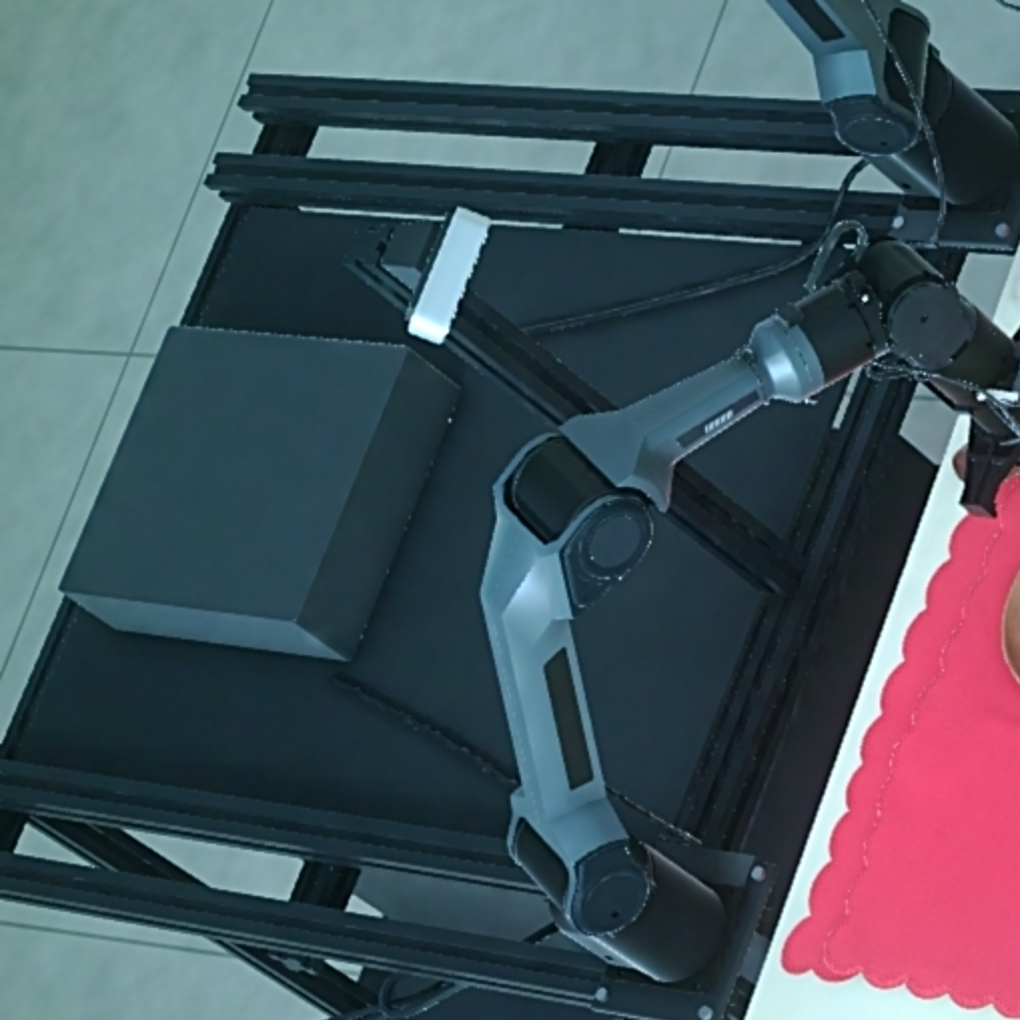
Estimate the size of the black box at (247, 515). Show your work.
Actual span ≈ 24.7 cm
Edge pixels: (197, 640), (320, 338)
Apparent span = √((320 - 197)² + (640 - 338)²) = 326 px
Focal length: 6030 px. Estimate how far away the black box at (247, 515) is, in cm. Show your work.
Distance = focal length × actual span / apparent span = 6030 × 24.7 / 326 = 456.9 cm
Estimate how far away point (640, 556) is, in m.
3.860
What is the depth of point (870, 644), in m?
4.562
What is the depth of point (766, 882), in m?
4.107
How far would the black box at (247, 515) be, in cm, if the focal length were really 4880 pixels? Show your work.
Distance = focal length × actual span / apparent span = 4880 × 24.7 / 326 = 369.7 cm
